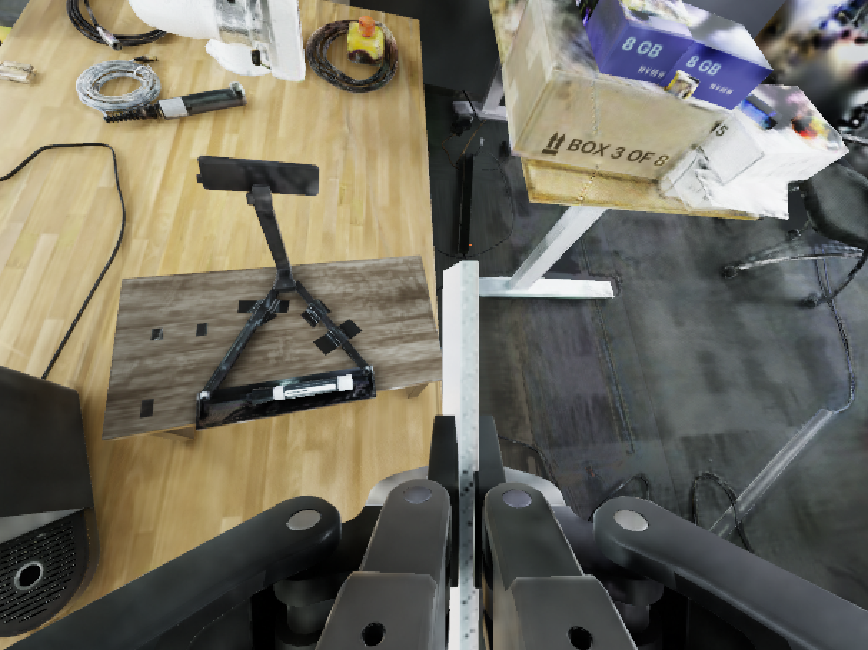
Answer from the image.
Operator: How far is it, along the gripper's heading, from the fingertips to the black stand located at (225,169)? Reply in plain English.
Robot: 28.3 cm along the approach axis.
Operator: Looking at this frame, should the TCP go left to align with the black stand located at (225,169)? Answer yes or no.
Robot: yes
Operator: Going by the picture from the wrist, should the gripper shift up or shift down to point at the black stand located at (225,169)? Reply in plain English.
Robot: Nudge it up.
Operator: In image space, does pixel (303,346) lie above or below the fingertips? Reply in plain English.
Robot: Pixel (303,346) appears above the fingertips in the shot.
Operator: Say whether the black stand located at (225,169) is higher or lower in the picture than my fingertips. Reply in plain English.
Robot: In the picture, the black stand located at (225,169) appears higher than the fingertips.
